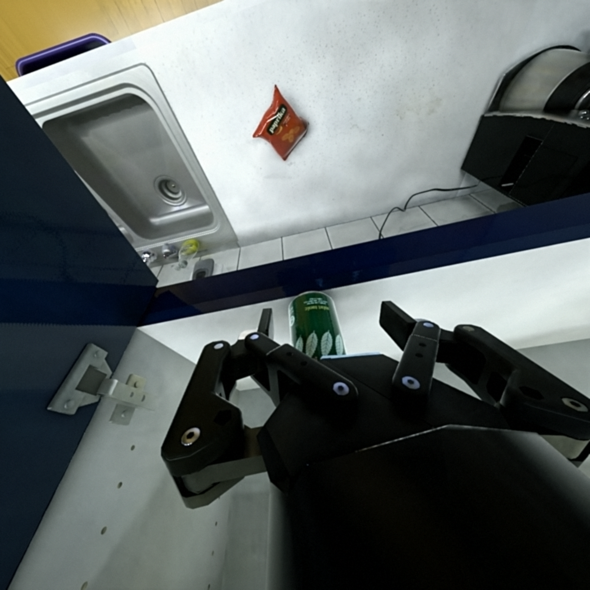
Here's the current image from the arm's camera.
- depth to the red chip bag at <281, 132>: 58.5 centimetres
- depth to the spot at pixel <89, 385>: 19.1 centimetres
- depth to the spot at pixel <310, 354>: 18.7 centimetres
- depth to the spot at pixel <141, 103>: 64.4 centimetres
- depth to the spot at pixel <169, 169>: 79.9 centimetres
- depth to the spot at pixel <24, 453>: 14.4 centimetres
